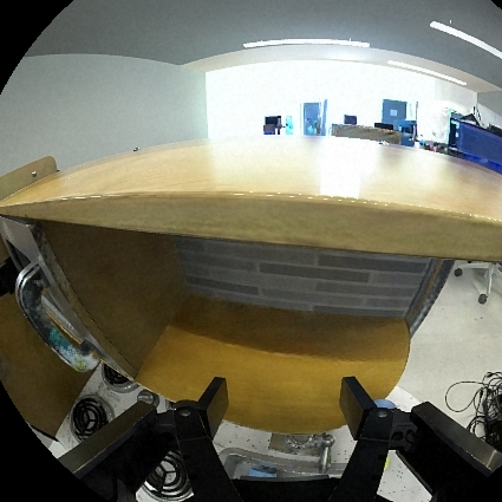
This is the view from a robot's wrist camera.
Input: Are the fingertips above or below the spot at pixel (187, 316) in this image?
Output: In the image, the fingertips are below the spot at pixel (187, 316).
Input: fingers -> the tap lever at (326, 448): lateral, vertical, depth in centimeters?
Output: Expressed in the hand's own frame, the displacement to the tap lever at (326, 448) is 6.7cm to the right, 21.3cm down and 13.2cm forward.
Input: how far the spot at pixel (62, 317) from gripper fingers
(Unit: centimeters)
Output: Distance from the fingertips to the spot at pixel (62, 317): 26.0cm.
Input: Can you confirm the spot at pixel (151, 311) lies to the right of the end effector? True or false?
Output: False.
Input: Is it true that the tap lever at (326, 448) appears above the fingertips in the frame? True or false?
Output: False.
